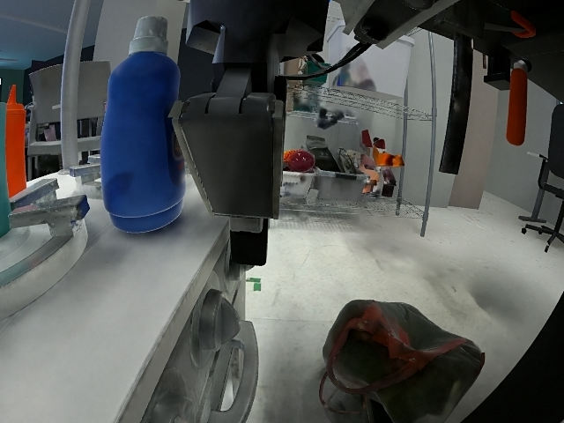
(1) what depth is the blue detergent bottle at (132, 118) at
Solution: 104 mm
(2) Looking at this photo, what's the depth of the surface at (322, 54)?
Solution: 1481 mm
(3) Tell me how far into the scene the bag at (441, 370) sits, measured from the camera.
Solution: 262 mm
